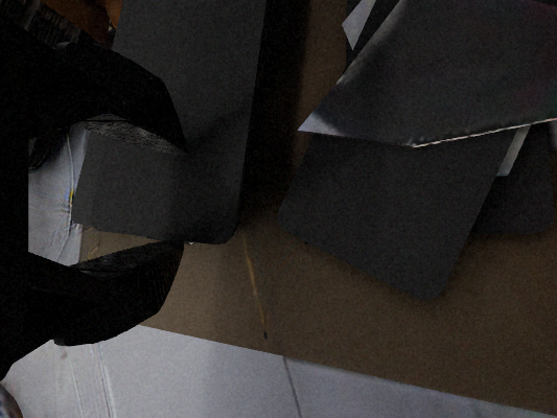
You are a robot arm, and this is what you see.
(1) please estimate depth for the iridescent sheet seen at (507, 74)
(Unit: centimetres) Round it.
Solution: 18 cm.
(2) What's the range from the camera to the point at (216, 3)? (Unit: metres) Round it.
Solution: 0.21 m.
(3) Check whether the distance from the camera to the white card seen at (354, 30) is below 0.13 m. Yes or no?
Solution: No.
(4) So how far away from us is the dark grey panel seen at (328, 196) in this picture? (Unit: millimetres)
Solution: 214 mm.
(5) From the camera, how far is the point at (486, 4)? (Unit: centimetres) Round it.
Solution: 19 cm.
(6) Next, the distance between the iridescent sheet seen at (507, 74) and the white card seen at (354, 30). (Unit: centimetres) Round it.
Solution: 10 cm.
